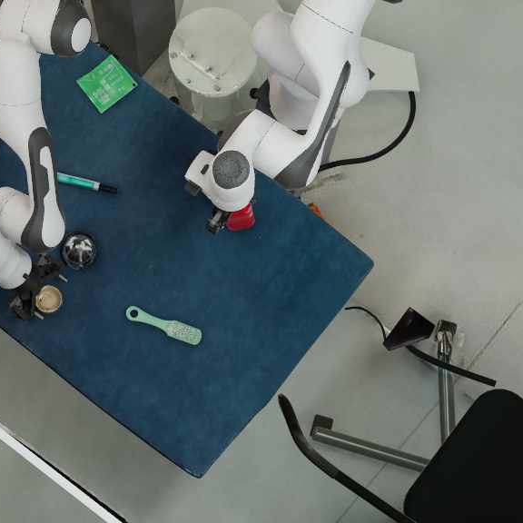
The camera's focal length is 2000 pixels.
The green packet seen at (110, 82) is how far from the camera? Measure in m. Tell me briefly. About 4.33 m.
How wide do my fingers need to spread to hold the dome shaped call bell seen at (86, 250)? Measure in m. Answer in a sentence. That'd be about 0.08 m.
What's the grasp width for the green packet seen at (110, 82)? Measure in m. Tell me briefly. Roughly 0.10 m.
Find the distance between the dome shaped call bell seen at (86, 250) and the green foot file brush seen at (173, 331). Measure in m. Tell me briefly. Just about 0.25 m.
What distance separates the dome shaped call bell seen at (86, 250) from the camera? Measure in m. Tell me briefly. Maybe 4.25 m.
